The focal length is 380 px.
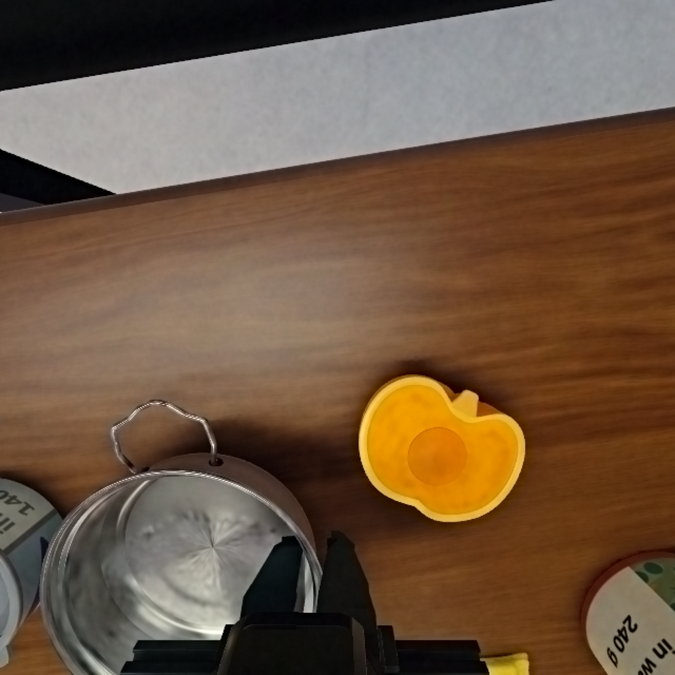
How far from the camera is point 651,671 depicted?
0.139 m

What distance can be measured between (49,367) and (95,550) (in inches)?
2.99

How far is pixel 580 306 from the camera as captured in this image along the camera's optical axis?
0.156 m

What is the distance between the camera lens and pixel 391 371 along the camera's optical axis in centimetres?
16.0

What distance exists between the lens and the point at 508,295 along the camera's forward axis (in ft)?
0.509

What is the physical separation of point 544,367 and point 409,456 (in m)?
0.072

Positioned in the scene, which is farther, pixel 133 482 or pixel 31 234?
pixel 31 234

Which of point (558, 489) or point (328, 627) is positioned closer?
point (328, 627)

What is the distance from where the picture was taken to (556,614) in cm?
17.7

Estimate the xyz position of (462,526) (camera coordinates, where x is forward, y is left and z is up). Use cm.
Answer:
(17.1, -5.6, -8.4)

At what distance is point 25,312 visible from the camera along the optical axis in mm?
157

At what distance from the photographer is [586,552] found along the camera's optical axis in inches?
6.80

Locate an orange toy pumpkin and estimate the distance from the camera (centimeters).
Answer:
[399,448], 13.6 centimeters

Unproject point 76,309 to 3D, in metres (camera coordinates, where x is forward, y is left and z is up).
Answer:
(0.156, 0.106, 0.011)

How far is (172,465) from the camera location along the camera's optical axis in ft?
0.455

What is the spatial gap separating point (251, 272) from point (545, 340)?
12.4 cm

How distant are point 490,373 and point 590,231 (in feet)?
0.223
